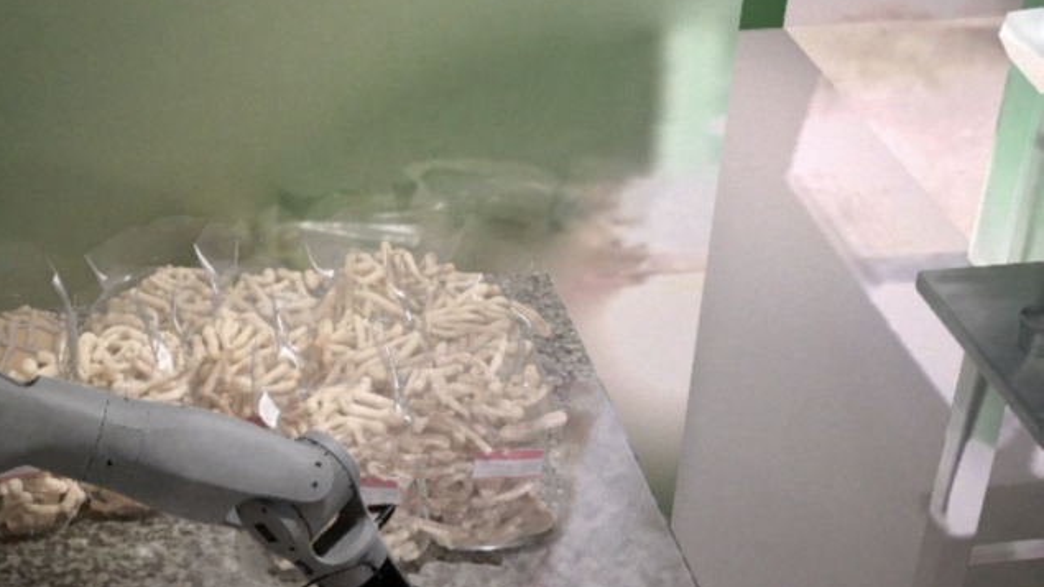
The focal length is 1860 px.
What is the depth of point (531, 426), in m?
2.318
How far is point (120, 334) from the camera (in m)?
2.429
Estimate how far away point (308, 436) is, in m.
1.697
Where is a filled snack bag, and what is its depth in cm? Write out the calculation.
Pixel: (467, 410)
Opposite edges: (451, 315), (519, 545)
Size in pixels = √((519 − 451)² + (545 − 315)²) = 240 px
True size ≈ 31.2 cm
Distance from the camera = focal length × true size ÷ size in pixels = 1860 × 31.2 ÷ 240 = 241.8 cm
